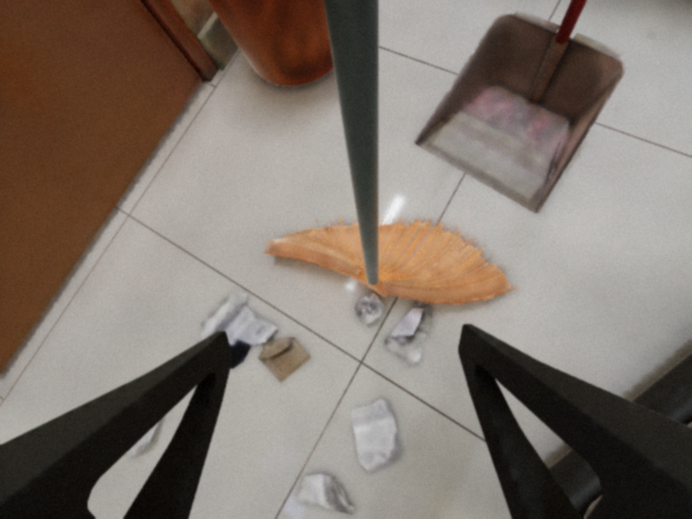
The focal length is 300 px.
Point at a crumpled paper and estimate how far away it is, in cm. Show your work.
Position in the image: (408, 330)
Opposite edges: (397, 355), (432, 313)
Span in the image = sqrt((432 - 397)^2 + (355 - 313)^2) = 55 px
True span ≈ 9.6 cm
Depth = focal length * true span / span in the image = 300 * 9.6 / 55 = 52.4 cm
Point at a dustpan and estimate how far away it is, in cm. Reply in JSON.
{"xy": [555, 101], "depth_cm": 54.8}
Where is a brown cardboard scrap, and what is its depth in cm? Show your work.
Position in the image: (288, 354)
Opposite edges: (267, 368), (298, 341)
Span in the image = sqrt((298 - 267)^2 + (368 - 341)^2) = 41 px
True span ≈ 7.5 cm
Depth = focal length * true span / span in the image = 300 * 7.5 / 41 = 54.9 cm
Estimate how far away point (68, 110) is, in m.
0.51
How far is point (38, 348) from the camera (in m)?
0.63
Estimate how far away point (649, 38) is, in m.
0.57
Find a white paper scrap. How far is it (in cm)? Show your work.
Position in the image: (383, 441)
Opposite edges: (355, 440), (396, 430)
Span in the image = sqrt((396 - 355)^2 + (440 - 430)^2) = 42 px
True span ≈ 7.1 cm
Depth = focal length * true span / span in the image = 300 * 7.1 / 42 = 50.7 cm
